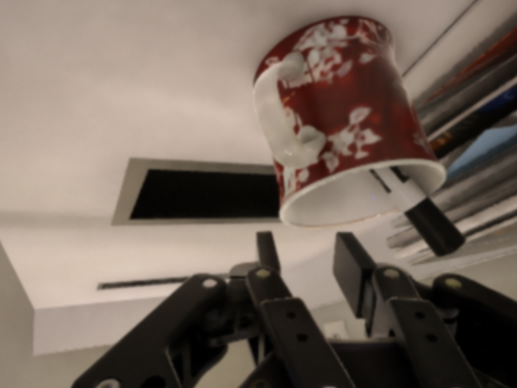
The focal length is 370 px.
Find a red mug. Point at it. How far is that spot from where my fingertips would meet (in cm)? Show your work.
Where the fingertips would meet: pixel (302, 250), depth ≈ 17.4 cm
Red mug: pixel (316, 86), depth ≈ 19.4 cm
Forward = object depth - fingertip depth = 19.4 - 17.4 = 2.0 cm
Right of the fingertips ≈ 1.1 cm
Down from the fingertips ≈ -8.4 cm
Straight-line distance = √(forward² + right² + down²) = √(2.0² + 1.1² + (-8.4)²) = 8.7 cm
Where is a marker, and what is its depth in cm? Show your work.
Location: (400, 195)
Edges: (386, 192), (407, 174)
Apparent size = √((407 - 386)² + (192 - 174)²) = 28 px
Real size ≈ 1.5 cm
Depth = focal length × real size / apparent size = 370 × 1.5 / 28 = 19.8 cm
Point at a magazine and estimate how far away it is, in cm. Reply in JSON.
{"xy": [512, 150], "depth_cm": 23.5}
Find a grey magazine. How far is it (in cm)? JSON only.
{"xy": [441, 114], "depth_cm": 27.1}
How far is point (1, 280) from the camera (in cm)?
88.9
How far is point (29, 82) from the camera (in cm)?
21.1
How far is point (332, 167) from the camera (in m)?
0.18
